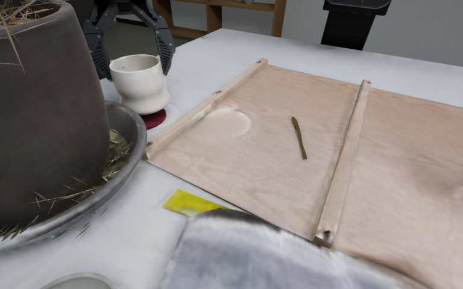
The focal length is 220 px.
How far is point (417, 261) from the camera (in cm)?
23.4
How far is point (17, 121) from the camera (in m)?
0.179
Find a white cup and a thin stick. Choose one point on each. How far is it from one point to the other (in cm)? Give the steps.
White cup: pixel (143, 85), depth ≈ 36.5 cm
Thin stick: pixel (304, 153), depth ≈ 35.4 cm
Gap across the image ≈ 28.1 cm
Depth gap = 36.5 - 35.4 = 1.1 cm
Total distance = √(gap across the image² + depth gap²) = √(28.1² + 1.1²) = 28.1 cm
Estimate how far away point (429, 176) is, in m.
0.325
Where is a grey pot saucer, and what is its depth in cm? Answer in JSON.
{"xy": [118, 114], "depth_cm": 38.3}
